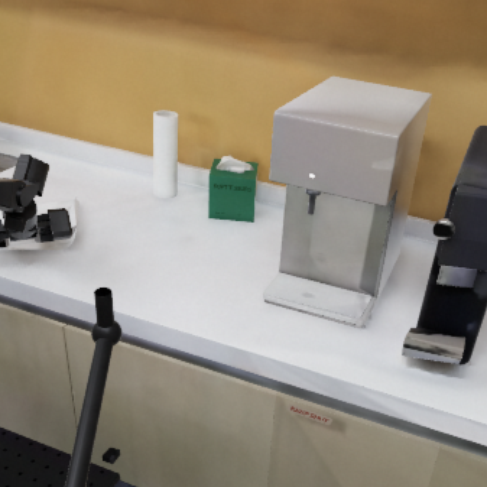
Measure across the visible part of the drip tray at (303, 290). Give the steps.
Physical size ≈ 20.1 cm
Opposite edges: (270, 282), (366, 307)
Size in pixels = √((366 - 270)² + (307 - 282)²) = 99 px
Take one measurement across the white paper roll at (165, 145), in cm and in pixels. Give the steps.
Physical size ≈ 21.7 cm
Opposite edges: (165, 111), (165, 197)
Size in pixels = 197 - 111 = 86 px
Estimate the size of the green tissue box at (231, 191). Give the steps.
Physical size ≈ 15.1 cm
Opposite edges: (230, 221), (234, 159)
Size in pixels = √((234 - 230)² + (221 - 159)²) = 62 px
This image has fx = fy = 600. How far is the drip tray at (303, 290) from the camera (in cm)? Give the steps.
Depth = focal length × physical size / size in pixels = 600 × 20.1 / 99 = 121.8 cm
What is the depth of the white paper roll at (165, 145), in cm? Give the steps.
Depth = focal length × physical size / size in pixels = 600 × 21.7 / 86 = 151.4 cm
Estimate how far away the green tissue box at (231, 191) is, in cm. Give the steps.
Depth = focal length × physical size / size in pixels = 600 × 15.1 / 62 = 146.1 cm
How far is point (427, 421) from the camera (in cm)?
99.9
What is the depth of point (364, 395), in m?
1.02
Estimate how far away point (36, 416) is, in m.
1.39
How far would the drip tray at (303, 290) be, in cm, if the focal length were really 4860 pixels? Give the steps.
Depth = focal length × physical size / size in pixels = 4860 × 20.1 / 99 = 986.7 cm
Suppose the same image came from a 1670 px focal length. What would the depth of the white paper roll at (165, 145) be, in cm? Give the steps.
Depth = focal length × physical size / size in pixels = 1670 × 21.7 / 86 = 421.4 cm
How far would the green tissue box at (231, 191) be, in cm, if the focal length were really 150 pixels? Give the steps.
Depth = focal length × physical size / size in pixels = 150 × 15.1 / 62 = 36.5 cm
